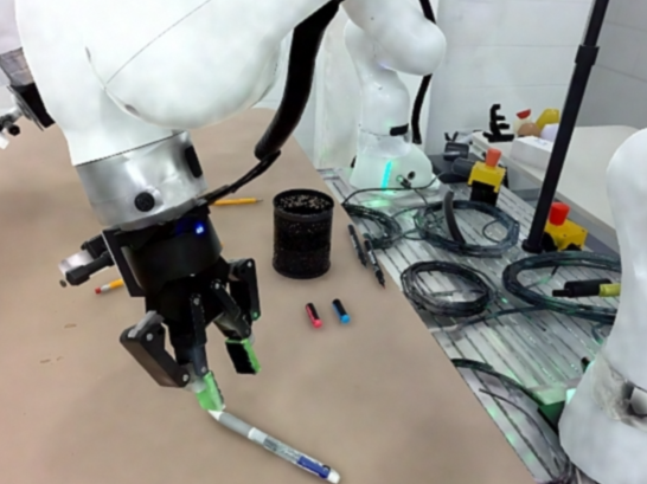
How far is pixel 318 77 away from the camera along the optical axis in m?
2.424

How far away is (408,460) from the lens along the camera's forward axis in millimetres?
490

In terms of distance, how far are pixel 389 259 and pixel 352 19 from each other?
48.9 cm

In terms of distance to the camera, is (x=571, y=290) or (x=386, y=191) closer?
(x=571, y=290)

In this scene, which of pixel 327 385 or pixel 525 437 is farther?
pixel 525 437

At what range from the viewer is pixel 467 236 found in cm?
116.1

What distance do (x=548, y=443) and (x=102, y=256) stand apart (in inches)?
22.27

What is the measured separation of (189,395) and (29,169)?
66.7 centimetres

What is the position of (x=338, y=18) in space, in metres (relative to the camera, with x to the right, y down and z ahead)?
(0.061, -0.915, 2.196)

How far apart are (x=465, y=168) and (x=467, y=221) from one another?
0.171 meters

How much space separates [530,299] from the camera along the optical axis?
0.928m

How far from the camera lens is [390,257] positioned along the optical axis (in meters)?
1.069

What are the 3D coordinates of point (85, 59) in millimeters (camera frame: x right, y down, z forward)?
(-155, -119, 356)

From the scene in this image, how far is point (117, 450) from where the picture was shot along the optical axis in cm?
48.7

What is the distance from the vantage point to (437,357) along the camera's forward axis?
611 mm

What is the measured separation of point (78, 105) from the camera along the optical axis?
36.6 centimetres

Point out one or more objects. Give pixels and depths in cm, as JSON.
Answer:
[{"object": "black mesh pen holder", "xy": [292, 249], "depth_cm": 71.2}]

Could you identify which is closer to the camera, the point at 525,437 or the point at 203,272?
the point at 203,272
